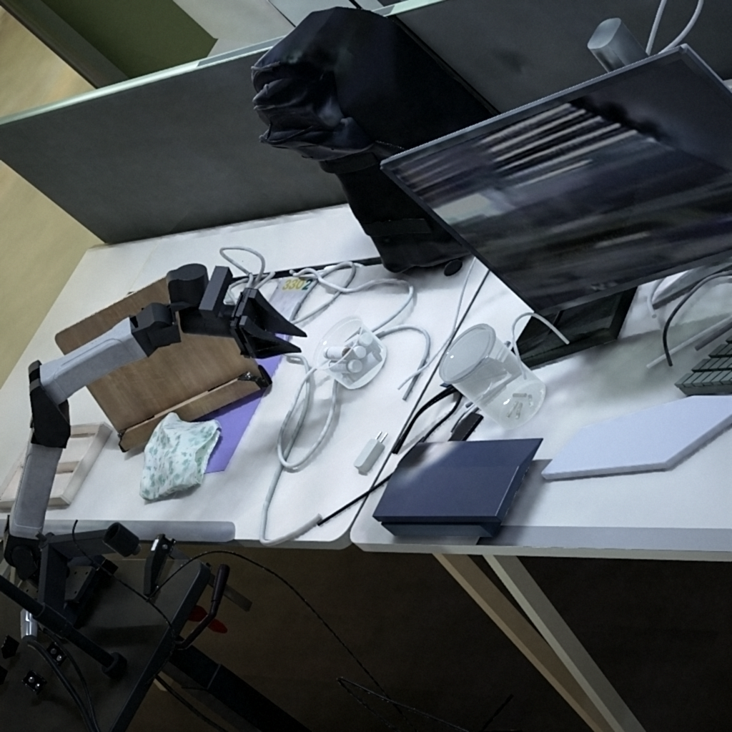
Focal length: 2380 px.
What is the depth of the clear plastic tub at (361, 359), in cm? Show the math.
Physical size ≈ 10.3 cm
Edges: (329, 375), (372, 332)
Size in the image = √((372 − 329)² + (375 − 332)²) = 61 px
Distance from the camera = focal length × physical size / size in the image = 2380 × 10.3 / 61 = 401.9 cm
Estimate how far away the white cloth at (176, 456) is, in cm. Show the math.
Physical size ≈ 15.1 cm
Edges: (160, 498), (190, 422)
Size in the image = √((190 − 160)² + (498 − 422)²) = 82 px
Distance from the camera = focal length × physical size / size in the image = 2380 × 15.1 / 82 = 438.3 cm
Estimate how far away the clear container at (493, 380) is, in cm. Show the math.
Physical size ≈ 9.5 cm
Edges: (482, 410), (525, 365)
Size in the image = √((525 − 482)² + (410 − 365)²) = 62 px
Distance from the camera = focal length × physical size / size in the image = 2380 × 9.5 / 62 = 364.7 cm
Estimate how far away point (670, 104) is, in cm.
310.0
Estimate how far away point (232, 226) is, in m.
4.884
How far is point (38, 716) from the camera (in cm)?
413.7
